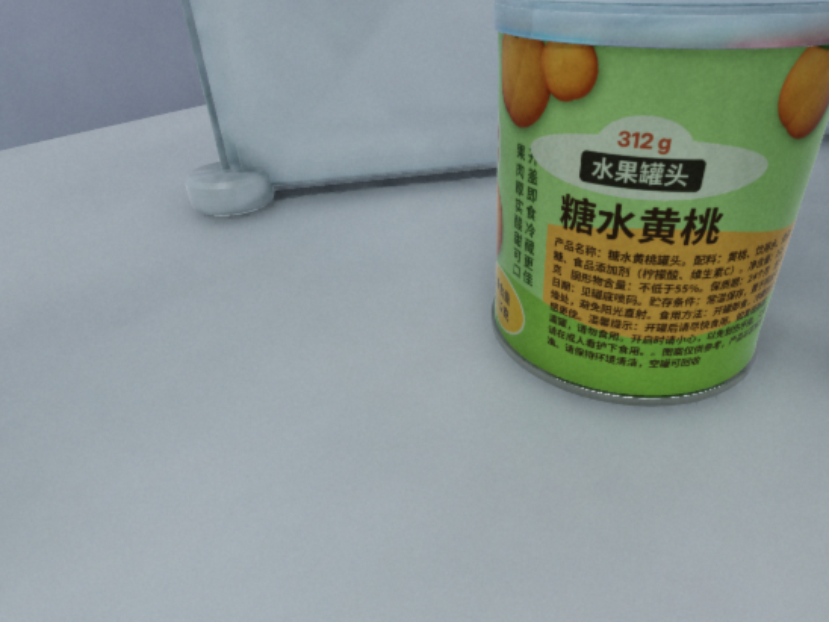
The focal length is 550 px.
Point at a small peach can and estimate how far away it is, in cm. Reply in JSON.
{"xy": [625, 180], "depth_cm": 10.6}
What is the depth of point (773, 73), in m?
0.09
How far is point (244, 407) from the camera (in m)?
0.13
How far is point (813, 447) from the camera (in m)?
0.12
